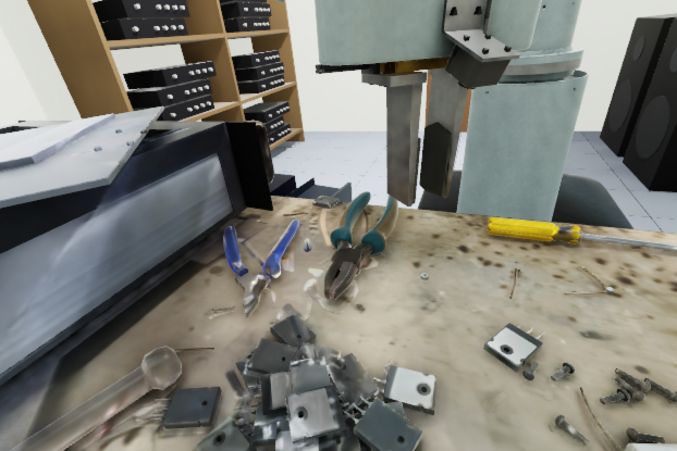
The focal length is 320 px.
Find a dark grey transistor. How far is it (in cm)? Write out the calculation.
Position in the image: (380, 430)
Endpoints: (369, 446), (395, 410)
Span in pixels = √((395 − 369)² + (446 − 410)²) = 44 px
True span ≈ 2.0 cm
Distance = focal length × true span / span in pixels = 320 × 2.0 / 44 = 14.5 cm
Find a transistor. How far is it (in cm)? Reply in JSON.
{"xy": [299, 335], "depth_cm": 21.4}
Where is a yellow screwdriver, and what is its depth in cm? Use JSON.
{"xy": [576, 235], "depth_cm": 26.2}
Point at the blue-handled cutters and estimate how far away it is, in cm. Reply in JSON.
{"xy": [258, 285], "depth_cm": 26.3}
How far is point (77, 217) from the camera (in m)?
0.223
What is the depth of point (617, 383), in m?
0.170
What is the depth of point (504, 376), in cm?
18.0
